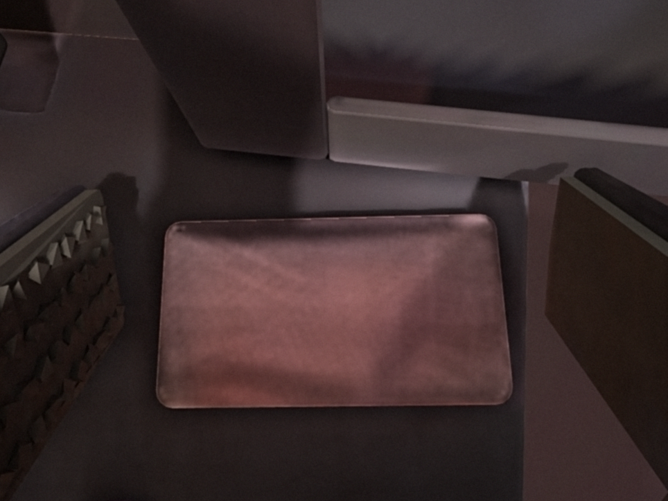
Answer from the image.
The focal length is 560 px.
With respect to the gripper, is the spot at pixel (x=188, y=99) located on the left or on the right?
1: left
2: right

1

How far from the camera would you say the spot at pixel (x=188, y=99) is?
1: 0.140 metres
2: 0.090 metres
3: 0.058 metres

2

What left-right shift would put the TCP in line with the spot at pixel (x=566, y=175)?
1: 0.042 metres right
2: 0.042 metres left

1

